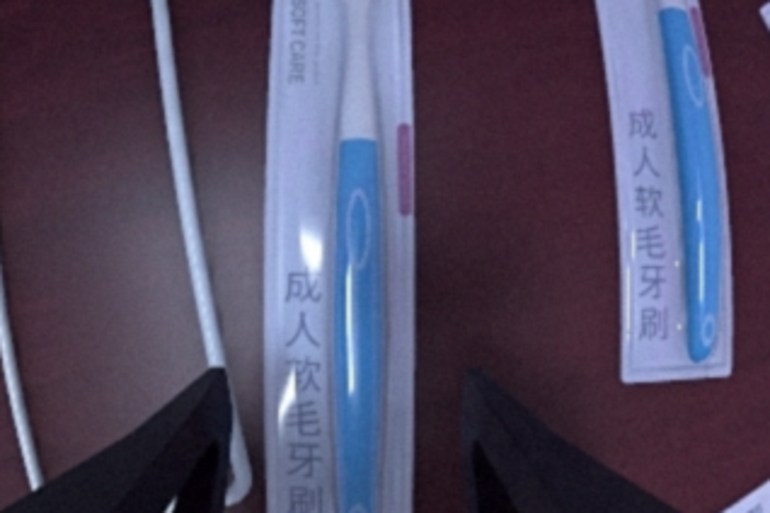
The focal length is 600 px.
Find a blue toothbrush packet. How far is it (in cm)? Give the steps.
Position in the image: (337, 10)
Edges: (266, 200), (413, 200)
Size in the image = 413 − 266 = 147 px
Actual size ≈ 3.9 cm
Depth = focal length × actual size ÷ size in the image = 600 × 3.9 ÷ 147 = 15.9 cm
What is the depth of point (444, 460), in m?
0.160
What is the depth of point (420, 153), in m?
0.161
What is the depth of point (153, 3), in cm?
15.6
